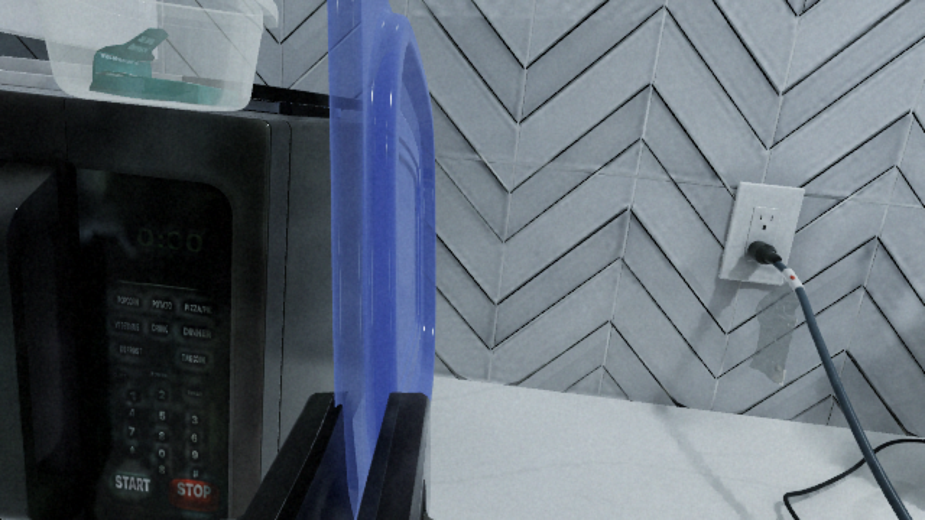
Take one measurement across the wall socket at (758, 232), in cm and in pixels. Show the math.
Actual size ≈ 7.8 cm
Endpoints: (730, 226), (793, 240)
Size in pixels = √((793 − 730)² + (240 − 226)²) = 65 px
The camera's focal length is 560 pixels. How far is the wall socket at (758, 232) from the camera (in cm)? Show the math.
Depth = focal length × actual size / size in pixels = 560 × 7.8 / 65 = 67.2 cm
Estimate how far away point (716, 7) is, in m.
0.636
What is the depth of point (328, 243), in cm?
41.4
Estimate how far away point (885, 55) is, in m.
0.634
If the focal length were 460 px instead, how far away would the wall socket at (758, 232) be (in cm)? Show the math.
Depth = focal length × actual size / size in pixels = 460 × 7.8 / 65 = 55.2 cm
